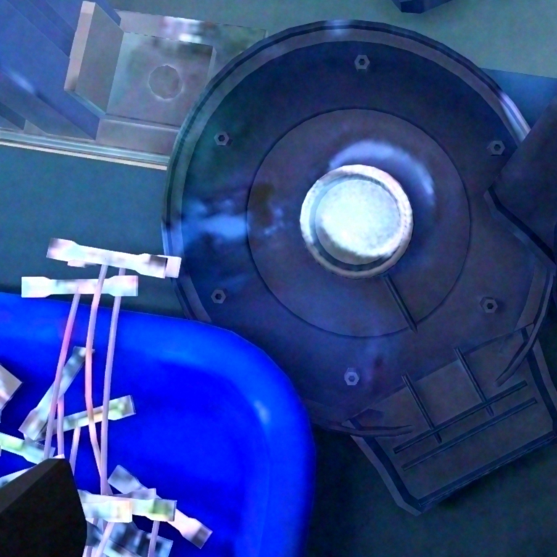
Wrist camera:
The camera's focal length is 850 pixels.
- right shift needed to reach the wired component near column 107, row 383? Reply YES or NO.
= NO
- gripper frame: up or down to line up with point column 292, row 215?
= down
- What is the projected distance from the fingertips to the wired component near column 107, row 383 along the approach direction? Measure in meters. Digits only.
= 0.098
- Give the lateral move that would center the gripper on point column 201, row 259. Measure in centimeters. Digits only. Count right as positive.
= -5.6
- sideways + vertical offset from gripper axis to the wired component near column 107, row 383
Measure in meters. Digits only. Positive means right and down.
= -0.078, 0.056
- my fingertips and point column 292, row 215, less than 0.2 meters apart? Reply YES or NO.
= YES
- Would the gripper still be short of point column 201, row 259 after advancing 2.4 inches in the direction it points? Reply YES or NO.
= YES
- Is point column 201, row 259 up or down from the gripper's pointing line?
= down
